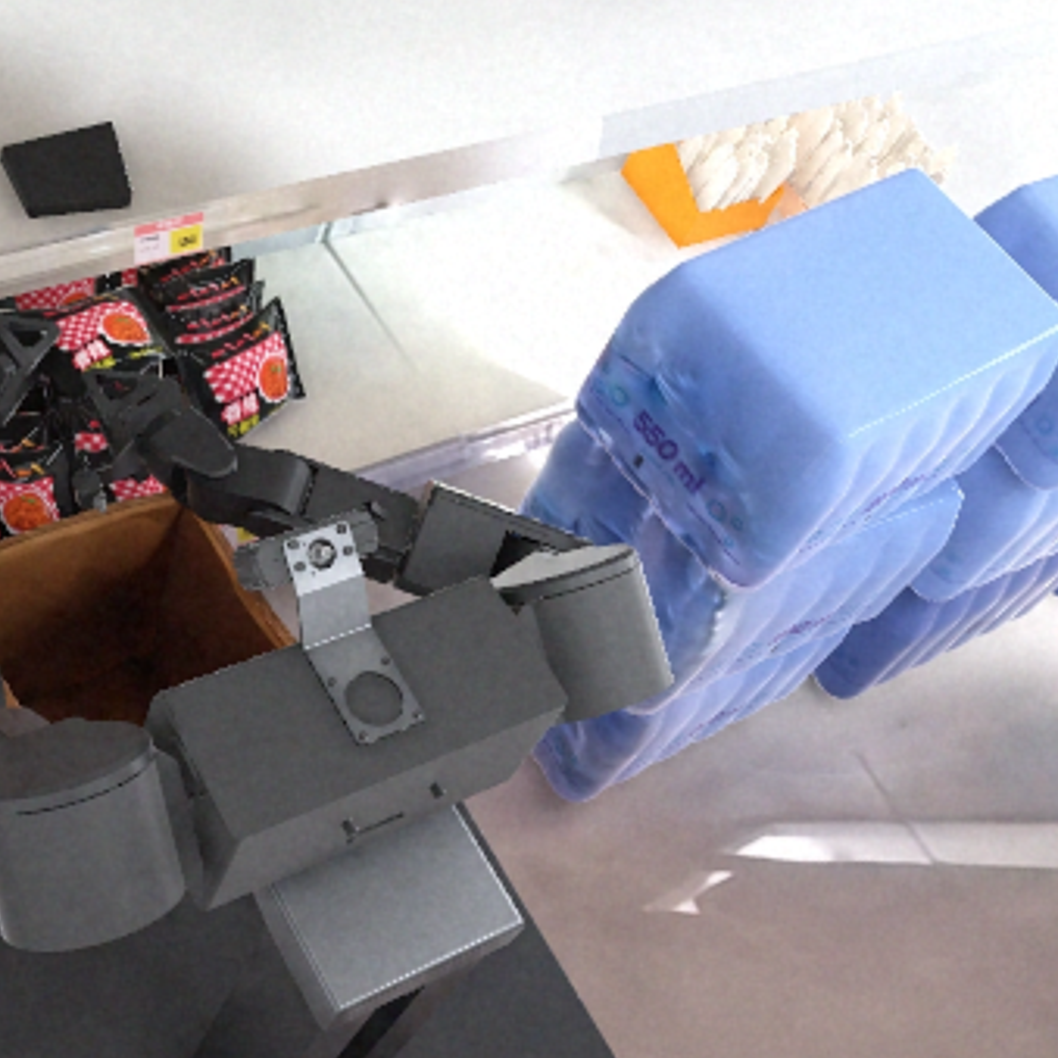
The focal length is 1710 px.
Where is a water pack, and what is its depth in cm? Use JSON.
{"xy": [747, 416], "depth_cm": 152.9}
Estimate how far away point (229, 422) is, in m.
2.003
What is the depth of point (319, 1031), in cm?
116.6
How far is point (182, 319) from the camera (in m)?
1.976
